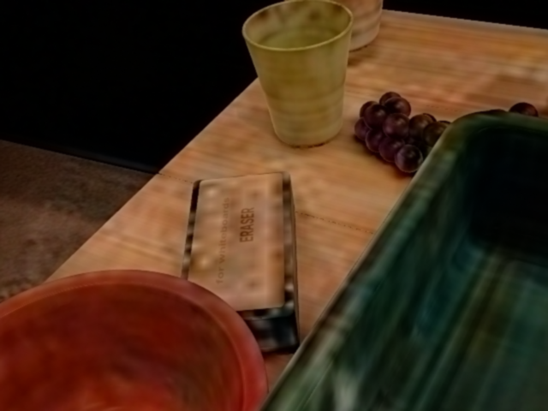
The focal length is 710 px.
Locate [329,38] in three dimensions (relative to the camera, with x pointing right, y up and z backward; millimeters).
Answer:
(41, 123, -524)

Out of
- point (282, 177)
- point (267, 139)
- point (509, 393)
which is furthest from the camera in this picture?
point (267, 139)

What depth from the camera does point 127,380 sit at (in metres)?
0.36

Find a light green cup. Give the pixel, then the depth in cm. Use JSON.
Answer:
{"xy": [312, 89], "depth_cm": 48.8}

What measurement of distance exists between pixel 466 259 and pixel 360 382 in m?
0.13

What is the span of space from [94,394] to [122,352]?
0.089ft

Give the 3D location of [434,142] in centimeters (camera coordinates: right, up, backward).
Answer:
(10.6, 4.2, -47.1)

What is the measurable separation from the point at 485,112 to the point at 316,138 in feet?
0.48

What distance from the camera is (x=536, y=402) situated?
33.7 cm

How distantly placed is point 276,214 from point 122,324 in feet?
0.39

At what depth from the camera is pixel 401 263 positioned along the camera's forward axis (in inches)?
13.17

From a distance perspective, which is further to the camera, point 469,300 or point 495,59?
point 495,59

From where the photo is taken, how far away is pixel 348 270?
0.43m

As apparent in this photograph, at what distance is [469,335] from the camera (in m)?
0.37

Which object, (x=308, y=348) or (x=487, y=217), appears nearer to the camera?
(x=308, y=348)

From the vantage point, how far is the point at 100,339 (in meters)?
0.36

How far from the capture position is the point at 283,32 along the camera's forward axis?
0.53 m

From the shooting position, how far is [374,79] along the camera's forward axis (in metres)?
0.59
